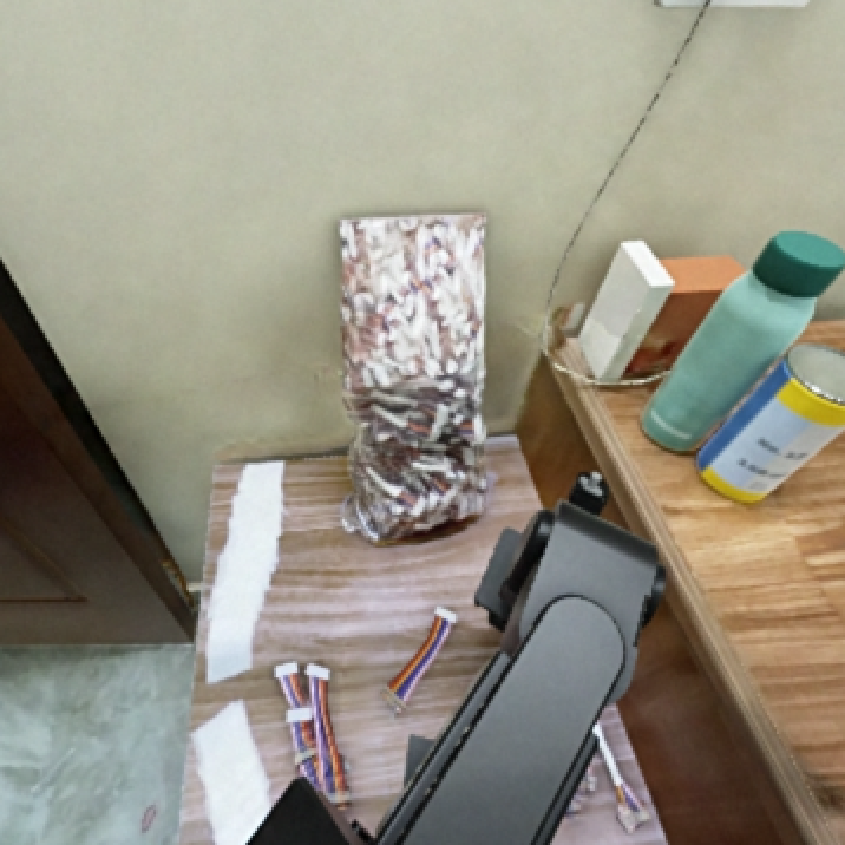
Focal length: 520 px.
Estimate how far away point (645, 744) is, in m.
0.457
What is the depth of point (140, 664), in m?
1.072
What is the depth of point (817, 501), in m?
0.447
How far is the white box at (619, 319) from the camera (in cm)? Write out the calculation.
Physical size ~ 13.1 cm
Edges: (593, 372), (652, 255)
Size in the image = sqrt((652 - 593)**2 + (372 - 255)**2) = 131 px
Depth = focal length * physical size / size in the image = 520 * 13.1 / 131 = 52.0 cm
